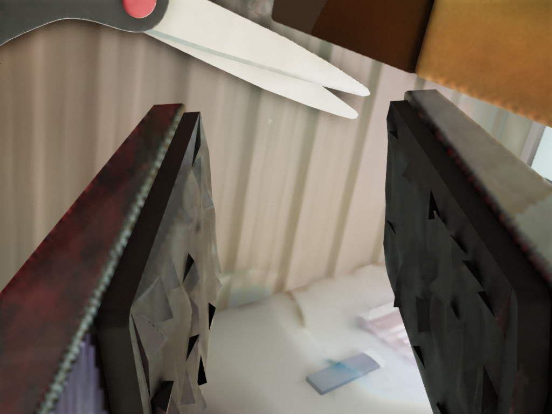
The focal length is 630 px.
I want to know how far the point at (178, 78) is from the camera.
A) 180 mm
B) 93 mm
C) 25 mm
D) 48 mm
Answer: A
Please determine how far apart the point at (26, 249) and the point at (226, 192) are.
A) 17 mm
B) 34 mm
C) 67 mm
Answer: C
Pick the farther one: the point at (214, 88) or the point at (247, 327).
A) the point at (214, 88)
B) the point at (247, 327)
Answer: B
distance from camera to the point at (105, 62)?
A) 76 mm
B) 35 mm
C) 164 mm
Answer: C
